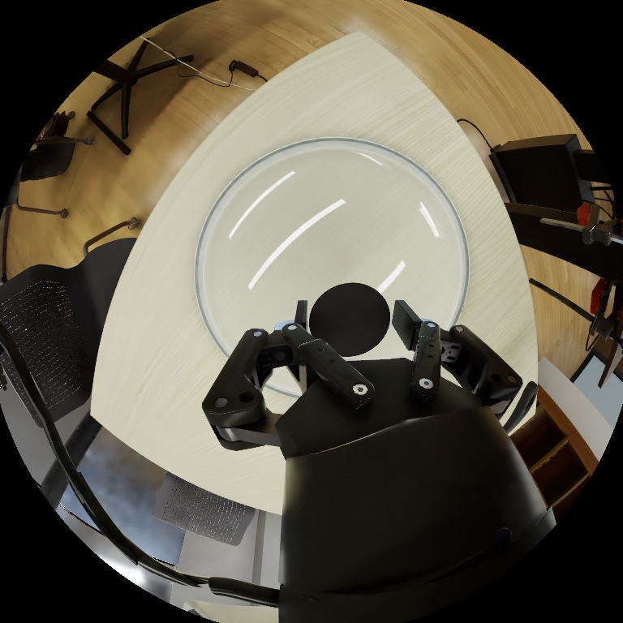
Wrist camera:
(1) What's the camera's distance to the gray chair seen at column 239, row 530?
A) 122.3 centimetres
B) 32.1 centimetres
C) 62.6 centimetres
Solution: C)
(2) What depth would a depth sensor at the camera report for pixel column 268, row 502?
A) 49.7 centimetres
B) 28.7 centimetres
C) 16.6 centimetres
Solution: A)
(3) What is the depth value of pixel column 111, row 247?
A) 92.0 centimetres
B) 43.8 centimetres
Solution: B)
